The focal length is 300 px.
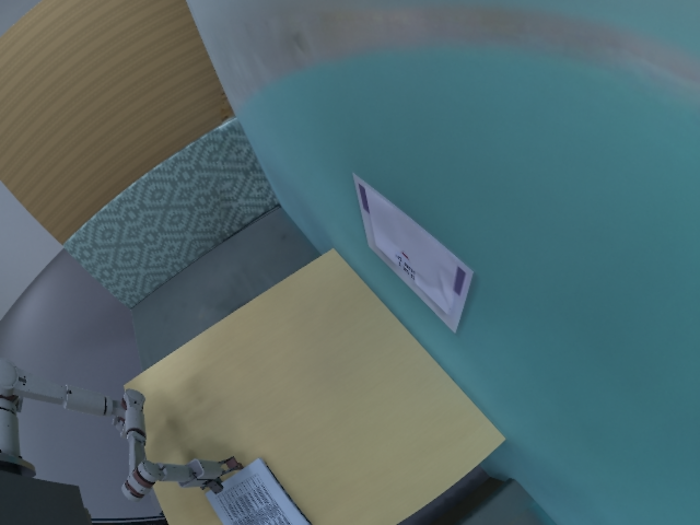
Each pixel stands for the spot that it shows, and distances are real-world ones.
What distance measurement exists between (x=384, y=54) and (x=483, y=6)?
0.451 feet

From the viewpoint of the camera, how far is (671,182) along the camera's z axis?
101mm

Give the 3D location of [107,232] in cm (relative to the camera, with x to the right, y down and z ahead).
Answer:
(-119.5, -14.8, 115.9)

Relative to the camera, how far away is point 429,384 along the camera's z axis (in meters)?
0.722

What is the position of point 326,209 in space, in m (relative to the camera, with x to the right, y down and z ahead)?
(-0.066, -0.148, 0.837)

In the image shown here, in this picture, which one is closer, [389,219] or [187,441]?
[389,219]

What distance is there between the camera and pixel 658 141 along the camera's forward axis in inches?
3.82

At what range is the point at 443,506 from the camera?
3.372 feet

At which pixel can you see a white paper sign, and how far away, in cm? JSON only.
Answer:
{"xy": [441, 272], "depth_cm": 45.0}

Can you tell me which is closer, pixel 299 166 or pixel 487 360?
pixel 487 360

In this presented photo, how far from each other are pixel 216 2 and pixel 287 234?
1.126 meters

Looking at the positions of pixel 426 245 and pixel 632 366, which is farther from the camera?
pixel 426 245

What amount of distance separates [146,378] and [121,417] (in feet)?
0.897

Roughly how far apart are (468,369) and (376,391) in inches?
10.33

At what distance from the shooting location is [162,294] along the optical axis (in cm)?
145.6

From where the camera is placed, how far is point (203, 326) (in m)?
1.294

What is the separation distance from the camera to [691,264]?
0.105 meters

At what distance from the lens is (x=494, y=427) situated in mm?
621
